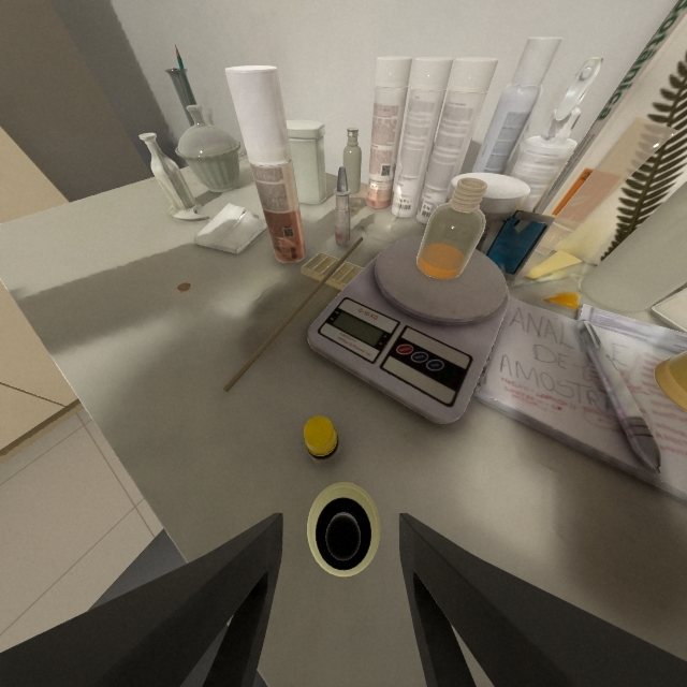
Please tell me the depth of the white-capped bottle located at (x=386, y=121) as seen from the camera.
Close to 339 millimetres.
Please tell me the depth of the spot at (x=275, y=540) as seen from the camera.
Close to 67 millimetres.
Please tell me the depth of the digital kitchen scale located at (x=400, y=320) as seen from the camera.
Close to 238 millimetres.
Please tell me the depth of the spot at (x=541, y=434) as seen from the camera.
Close to 194 millimetres.
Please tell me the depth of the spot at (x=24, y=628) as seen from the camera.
Close to 612 millimetres.
